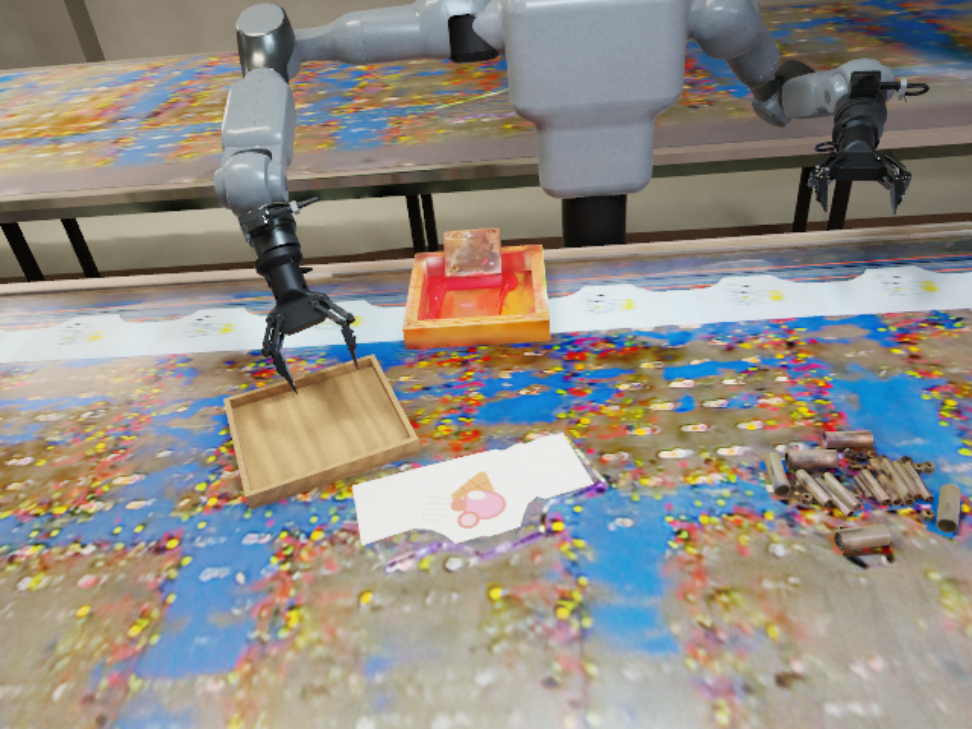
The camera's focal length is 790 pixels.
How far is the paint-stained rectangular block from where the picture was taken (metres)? 1.45m
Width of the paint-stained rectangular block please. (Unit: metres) 0.10m
